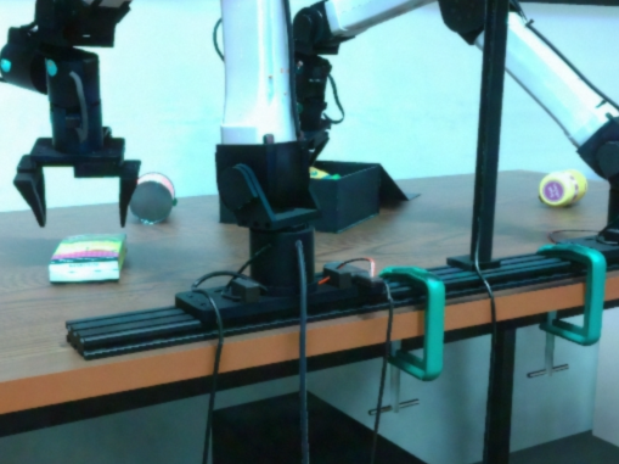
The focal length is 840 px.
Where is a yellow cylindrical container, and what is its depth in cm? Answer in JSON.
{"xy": [567, 190], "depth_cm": 141.2}
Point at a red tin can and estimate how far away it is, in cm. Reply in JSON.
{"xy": [157, 193], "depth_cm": 129.8}
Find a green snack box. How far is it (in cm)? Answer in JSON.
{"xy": [94, 266], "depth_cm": 93.7}
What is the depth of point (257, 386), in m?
1.773
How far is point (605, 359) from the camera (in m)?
2.217
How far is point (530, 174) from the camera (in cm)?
188.2
